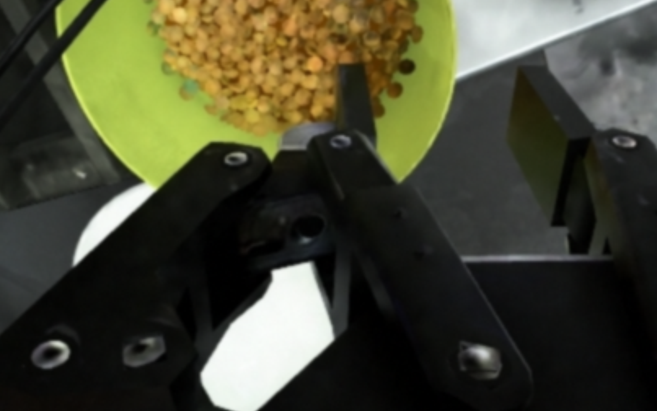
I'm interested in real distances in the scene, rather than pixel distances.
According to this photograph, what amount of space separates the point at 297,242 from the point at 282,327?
31.2 cm

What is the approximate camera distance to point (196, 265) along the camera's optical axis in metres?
0.10

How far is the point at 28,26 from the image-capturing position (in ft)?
0.28

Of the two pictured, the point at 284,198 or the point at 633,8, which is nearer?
the point at 284,198

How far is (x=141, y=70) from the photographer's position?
24.3 centimetres

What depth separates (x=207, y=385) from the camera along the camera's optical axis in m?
0.42

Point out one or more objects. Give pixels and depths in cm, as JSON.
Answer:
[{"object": "dried food", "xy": [287, 10], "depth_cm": 22.8}]

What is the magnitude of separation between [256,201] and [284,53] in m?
0.13

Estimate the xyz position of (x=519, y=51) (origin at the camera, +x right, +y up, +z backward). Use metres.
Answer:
(0.073, 0.059, -0.266)

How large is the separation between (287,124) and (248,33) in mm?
36

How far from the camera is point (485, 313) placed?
0.08 m

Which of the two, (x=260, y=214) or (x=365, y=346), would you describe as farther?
(x=260, y=214)

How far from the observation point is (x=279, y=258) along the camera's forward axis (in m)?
0.13

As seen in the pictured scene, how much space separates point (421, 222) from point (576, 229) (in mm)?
53

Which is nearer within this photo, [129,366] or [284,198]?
[129,366]

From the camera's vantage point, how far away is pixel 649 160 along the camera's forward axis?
0.394 feet

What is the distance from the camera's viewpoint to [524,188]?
1.245ft

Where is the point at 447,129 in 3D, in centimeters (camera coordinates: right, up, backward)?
(6.3, 4.0, -36.8)
